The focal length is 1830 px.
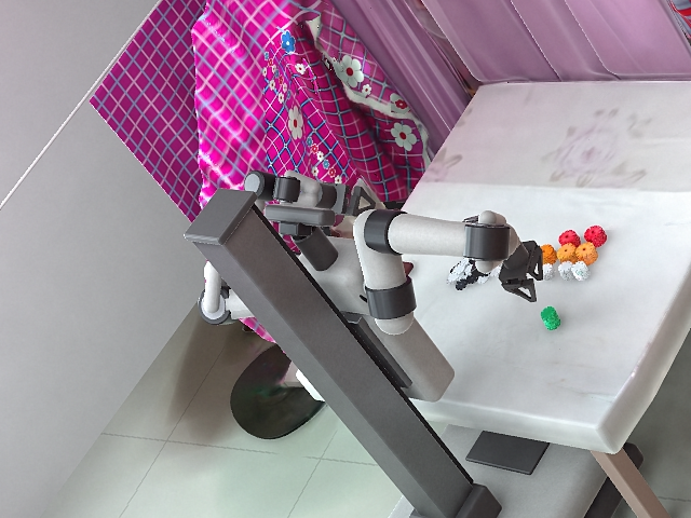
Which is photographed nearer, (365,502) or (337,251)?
(337,251)

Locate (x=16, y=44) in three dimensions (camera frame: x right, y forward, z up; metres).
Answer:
(-0.914, 5.092, 0.596)

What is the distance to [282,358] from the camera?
5.18 meters

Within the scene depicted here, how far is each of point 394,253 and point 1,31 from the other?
1913 mm

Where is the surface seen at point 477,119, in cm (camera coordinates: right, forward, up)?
(33.7, 465.9, 35.6)

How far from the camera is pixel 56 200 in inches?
205.94

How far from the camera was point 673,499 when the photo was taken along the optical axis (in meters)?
4.09

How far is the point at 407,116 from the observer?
4.95 m

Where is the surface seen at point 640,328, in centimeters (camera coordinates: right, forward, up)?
(61.7, 382.8, -14.6)

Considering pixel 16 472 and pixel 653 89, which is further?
pixel 16 472

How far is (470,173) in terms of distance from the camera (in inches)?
177.85

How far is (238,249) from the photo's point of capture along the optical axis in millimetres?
3510

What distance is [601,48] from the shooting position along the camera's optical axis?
4333 mm

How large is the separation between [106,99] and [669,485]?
5.311 feet

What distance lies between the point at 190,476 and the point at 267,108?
1.05 m

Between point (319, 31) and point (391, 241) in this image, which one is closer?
point (391, 241)

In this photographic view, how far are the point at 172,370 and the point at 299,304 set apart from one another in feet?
6.14

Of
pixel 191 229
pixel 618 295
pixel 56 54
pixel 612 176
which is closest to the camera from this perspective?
pixel 191 229

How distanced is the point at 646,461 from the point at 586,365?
485 mm

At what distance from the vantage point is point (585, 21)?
4.28 meters

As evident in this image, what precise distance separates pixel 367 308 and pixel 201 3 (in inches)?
50.59

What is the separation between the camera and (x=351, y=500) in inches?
182.92

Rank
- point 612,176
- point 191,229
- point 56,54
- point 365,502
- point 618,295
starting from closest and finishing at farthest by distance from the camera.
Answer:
point 191,229, point 618,295, point 612,176, point 365,502, point 56,54
